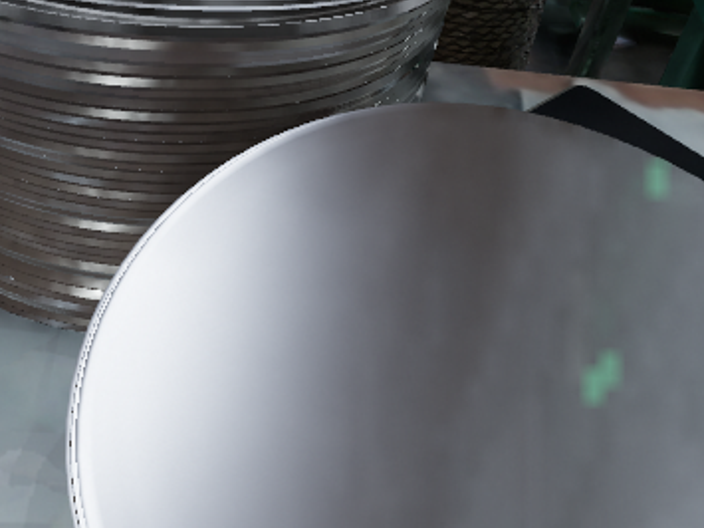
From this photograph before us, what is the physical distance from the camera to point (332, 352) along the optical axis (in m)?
0.231

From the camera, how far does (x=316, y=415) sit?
0.216 metres

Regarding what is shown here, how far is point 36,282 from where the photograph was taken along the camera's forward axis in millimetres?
347

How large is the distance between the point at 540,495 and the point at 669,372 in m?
0.060

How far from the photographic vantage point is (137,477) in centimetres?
19.3

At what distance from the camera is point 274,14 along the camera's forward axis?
0.281m

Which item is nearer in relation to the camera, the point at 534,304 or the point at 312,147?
the point at 534,304

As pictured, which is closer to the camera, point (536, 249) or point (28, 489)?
point (536, 249)

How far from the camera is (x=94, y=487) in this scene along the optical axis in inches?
7.44

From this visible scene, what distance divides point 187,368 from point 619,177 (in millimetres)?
156

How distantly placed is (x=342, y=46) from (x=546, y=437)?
140mm

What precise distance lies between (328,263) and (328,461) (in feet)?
0.206

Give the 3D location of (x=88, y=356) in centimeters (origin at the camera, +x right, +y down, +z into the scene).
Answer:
(-6.2, 2.2, 21.4)

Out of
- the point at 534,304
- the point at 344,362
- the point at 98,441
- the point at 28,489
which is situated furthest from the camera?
the point at 28,489

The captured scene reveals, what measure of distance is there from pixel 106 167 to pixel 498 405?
0.505 ft

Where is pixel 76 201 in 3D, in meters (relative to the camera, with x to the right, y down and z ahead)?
(-0.095, -0.021, 0.314)

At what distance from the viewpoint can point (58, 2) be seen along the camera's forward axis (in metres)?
0.266

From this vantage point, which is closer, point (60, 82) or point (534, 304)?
point (534, 304)

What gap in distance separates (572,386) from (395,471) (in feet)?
0.187

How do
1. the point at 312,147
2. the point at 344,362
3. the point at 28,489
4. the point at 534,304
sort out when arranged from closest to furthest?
the point at 344,362 < the point at 534,304 < the point at 312,147 < the point at 28,489

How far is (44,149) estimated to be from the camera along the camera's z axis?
0.982ft

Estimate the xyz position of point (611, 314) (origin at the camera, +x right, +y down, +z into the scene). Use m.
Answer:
(0.072, 0.014, 0.259)

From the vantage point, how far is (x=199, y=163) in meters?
0.306
